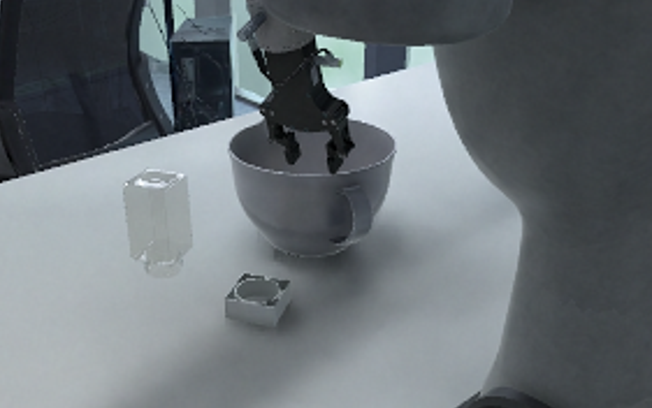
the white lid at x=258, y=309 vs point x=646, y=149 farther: the white lid at x=258, y=309
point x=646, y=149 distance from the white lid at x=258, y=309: 46 cm
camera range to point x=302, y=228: 83 cm
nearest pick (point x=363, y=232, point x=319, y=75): point x=319, y=75
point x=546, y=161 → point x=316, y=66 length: 31 cm
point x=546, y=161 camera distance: 40 cm
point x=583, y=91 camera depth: 36 cm
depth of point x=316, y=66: 66 cm
